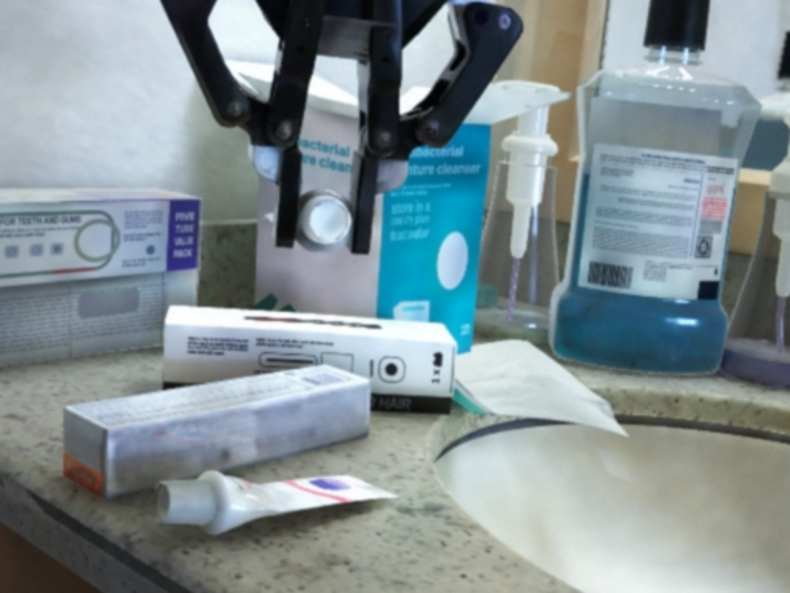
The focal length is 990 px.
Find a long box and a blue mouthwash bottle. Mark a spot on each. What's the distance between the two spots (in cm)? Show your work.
Long box: pixel (300, 400), depth ≈ 45.7 cm
Blue mouthwash bottle: pixel (647, 161), depth ≈ 66.9 cm
Gap in the image plane ≈ 24.3 cm
Depth gap = 66.9 - 45.7 = 21.2 cm
Total distance = sqrt(gap in the image plane^2 + depth gap^2) = sqrt(24.3^2 + 21.2^2) = 32.2 cm
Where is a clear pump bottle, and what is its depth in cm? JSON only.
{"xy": [786, 288], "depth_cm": 68.3}
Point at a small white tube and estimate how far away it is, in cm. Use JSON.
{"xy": [207, 494], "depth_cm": 36.1}
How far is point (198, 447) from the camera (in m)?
0.416
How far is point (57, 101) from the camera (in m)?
0.616
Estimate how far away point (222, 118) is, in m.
0.352
